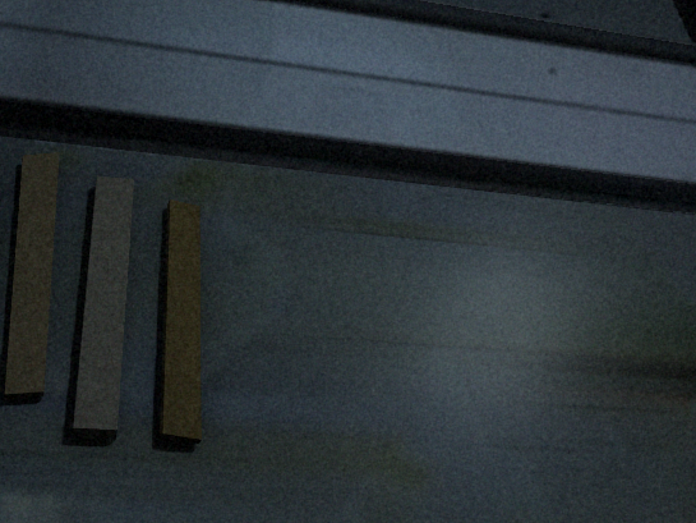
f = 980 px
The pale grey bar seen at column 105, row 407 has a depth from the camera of 10.8 in.
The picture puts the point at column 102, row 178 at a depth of 12.5 in.
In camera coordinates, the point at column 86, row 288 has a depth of 11.5 in.
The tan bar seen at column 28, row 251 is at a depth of 11.6 in.
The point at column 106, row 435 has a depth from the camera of 10.7 in.
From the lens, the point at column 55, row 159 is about 12.5 in away.
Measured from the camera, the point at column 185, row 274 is 12.0 in away.
